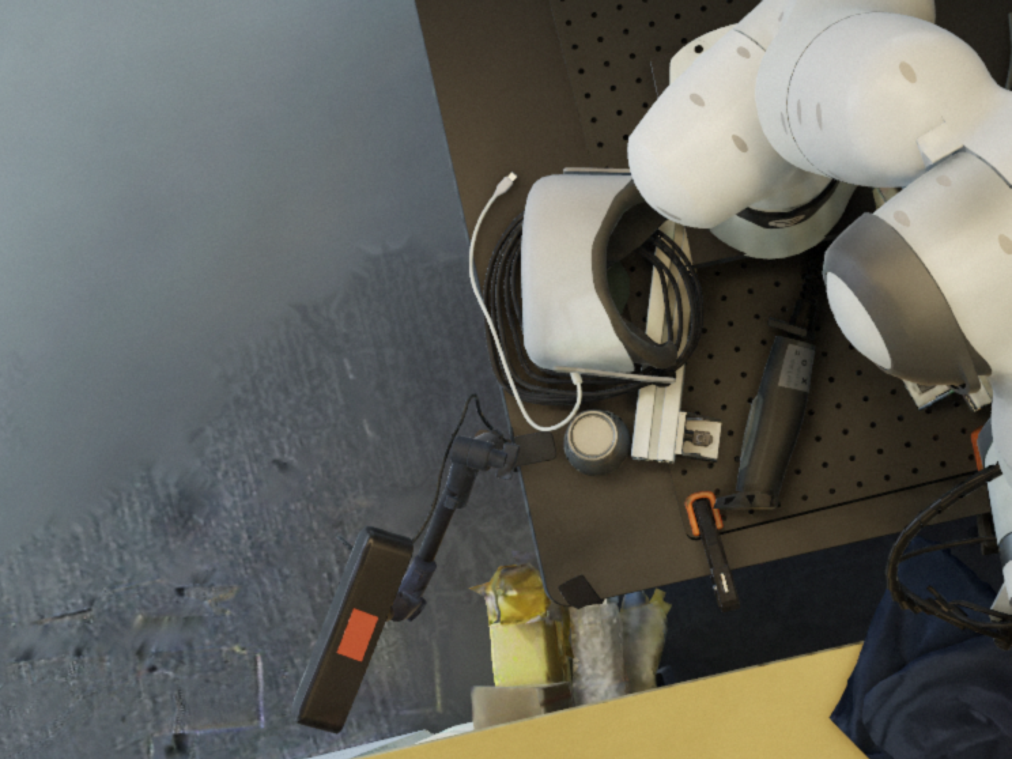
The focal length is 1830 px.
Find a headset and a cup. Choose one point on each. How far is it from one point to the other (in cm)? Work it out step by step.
Headset: at (592, 237), depth: about 163.3 cm
Cup: at (591, 433), depth: about 170.7 cm
Difference across the image: about 17.5 cm
Depth difference = 170.7 - 163.3 = 7.4 cm
Distance = sqrt(difference across the image^2 + depth difference^2) = sqrt(17.5^2 + 7.4^2) = 19.0 cm
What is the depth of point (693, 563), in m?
1.743
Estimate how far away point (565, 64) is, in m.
1.812
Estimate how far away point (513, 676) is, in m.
2.162
